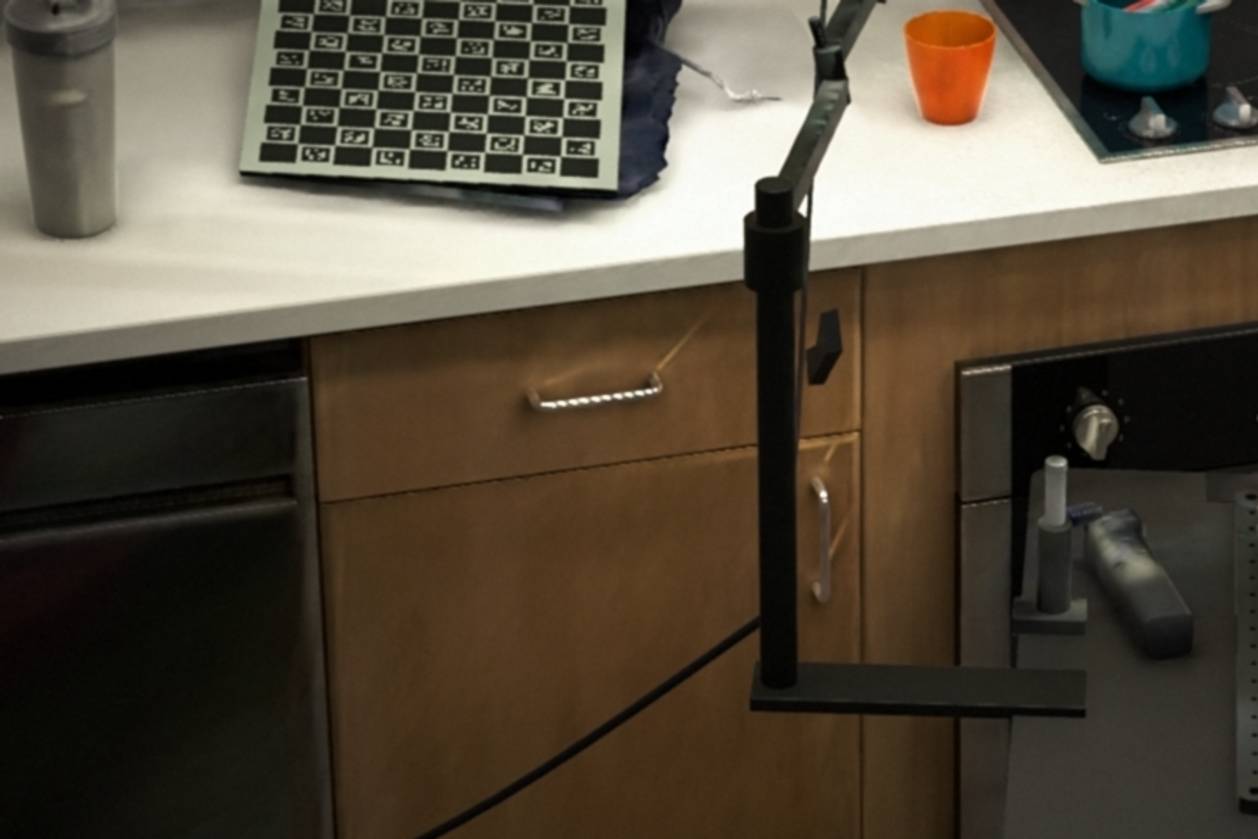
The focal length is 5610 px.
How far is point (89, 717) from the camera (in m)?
4.568
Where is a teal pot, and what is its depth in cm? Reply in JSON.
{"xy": [1116, 36], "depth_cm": 476.5}
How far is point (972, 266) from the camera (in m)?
4.636
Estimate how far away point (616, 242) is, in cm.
455.2
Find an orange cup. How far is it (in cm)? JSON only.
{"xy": [945, 92], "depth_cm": 472.4}
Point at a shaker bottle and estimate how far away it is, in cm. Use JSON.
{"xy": [63, 140], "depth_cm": 450.2}
